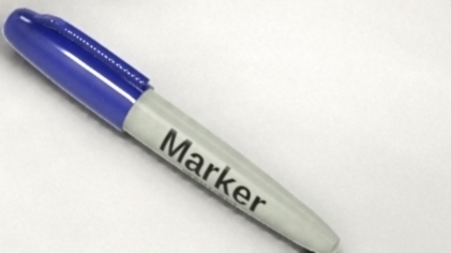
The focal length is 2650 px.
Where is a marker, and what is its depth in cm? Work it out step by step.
Pixel: (239, 181)
Opposite edges: (221, 197), (248, 159)
Size in the image = √((248 - 221)² + (197 - 159)²) = 47 px
Real size ≈ 1.5 cm
Distance = focal length · real size / size in the image = 2650 · 1.5 / 47 = 84.6 cm
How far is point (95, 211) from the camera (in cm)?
84.7
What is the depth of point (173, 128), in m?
0.86
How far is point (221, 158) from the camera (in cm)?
85.5
